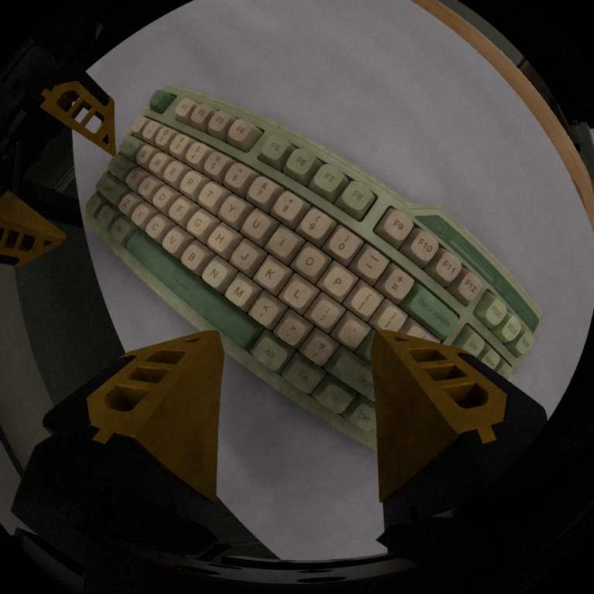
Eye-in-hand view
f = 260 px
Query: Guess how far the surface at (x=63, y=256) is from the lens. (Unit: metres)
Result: 0.900 m
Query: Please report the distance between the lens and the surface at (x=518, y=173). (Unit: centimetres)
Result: 15.8 cm
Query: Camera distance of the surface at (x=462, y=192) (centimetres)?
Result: 16.4 cm
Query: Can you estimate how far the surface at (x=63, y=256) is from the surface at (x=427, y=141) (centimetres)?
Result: 147.8 cm
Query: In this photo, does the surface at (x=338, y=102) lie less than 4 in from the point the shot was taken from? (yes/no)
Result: No
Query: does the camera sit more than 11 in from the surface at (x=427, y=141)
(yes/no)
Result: No
